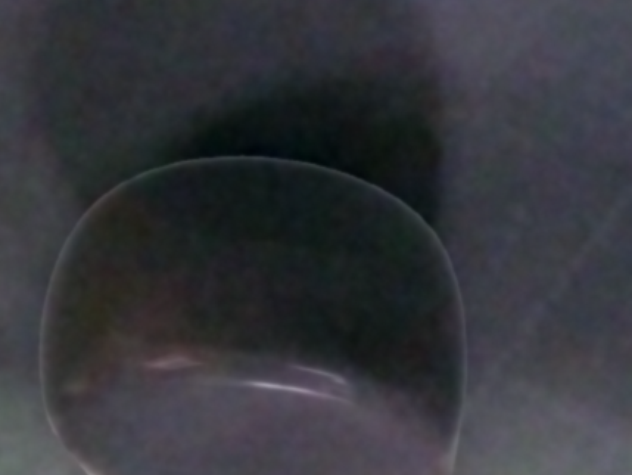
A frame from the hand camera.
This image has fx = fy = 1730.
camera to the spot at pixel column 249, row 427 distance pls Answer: ~6.8 centimetres
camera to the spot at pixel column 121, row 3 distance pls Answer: ~6.8 centimetres
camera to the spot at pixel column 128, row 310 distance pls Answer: ~6.6 centimetres
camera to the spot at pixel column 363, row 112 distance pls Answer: ~7.4 centimetres
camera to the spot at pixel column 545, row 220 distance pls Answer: ~8.1 centimetres
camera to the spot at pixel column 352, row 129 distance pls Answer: ~7.5 centimetres
